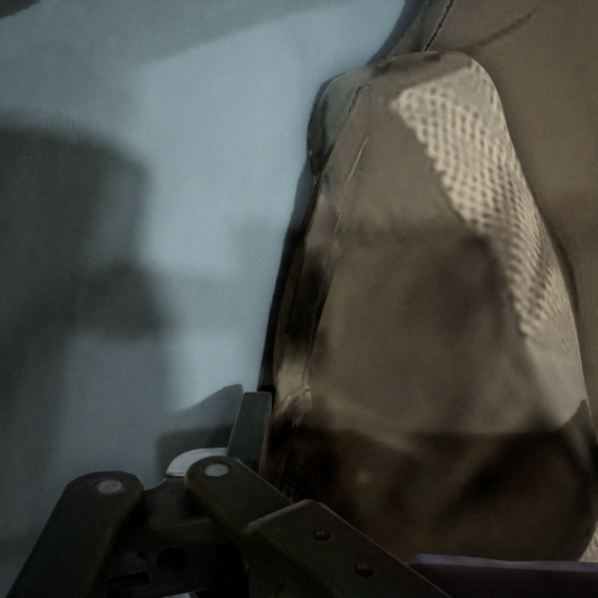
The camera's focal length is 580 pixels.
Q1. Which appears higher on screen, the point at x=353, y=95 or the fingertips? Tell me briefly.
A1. In the frame, the point at x=353, y=95 appears higher than the fingertips.

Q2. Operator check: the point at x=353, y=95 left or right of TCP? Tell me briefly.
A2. Left, that's it.

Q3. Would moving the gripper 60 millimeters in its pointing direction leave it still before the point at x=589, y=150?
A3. no

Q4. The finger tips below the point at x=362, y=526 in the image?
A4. No.

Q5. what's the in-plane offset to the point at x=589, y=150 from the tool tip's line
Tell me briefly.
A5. 51 millimeters right and 72 millimeters up.

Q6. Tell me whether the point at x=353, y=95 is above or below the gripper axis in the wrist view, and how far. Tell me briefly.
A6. That's 87 millimeters up, gripper frame.

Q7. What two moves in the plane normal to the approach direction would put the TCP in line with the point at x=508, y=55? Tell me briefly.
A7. Translate 22 millimeters right and 98 millimeters up.

